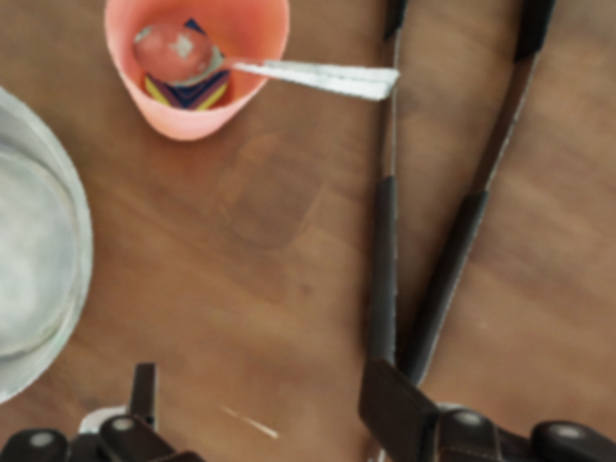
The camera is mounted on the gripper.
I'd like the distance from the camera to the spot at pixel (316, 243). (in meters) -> 0.316 m
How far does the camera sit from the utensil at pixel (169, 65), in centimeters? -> 25.1 cm
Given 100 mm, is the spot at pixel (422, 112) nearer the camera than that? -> no
